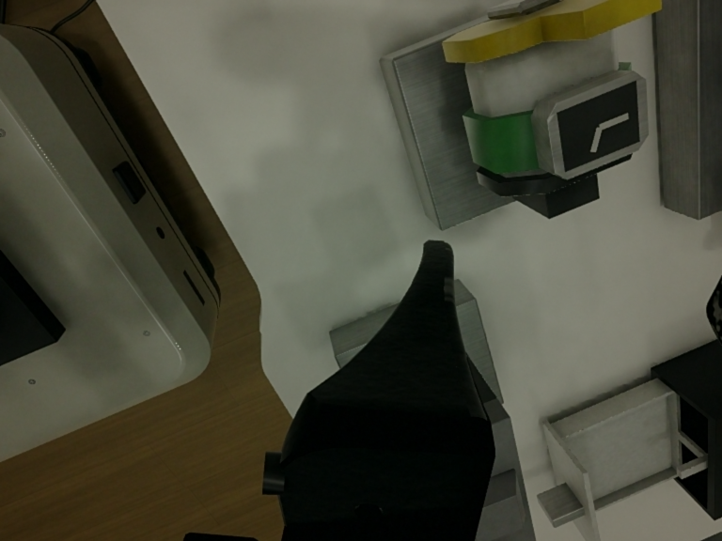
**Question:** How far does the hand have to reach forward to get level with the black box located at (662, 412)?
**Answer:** Around 13.9 centimeters forward.

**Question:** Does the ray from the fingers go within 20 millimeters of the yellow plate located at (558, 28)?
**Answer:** No

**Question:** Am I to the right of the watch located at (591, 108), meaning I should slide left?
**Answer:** No

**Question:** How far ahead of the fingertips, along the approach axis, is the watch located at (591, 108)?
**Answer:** 5.3 centimeters from the fingertips.

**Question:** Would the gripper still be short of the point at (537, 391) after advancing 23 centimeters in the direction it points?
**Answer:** No

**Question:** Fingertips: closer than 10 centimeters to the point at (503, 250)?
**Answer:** No

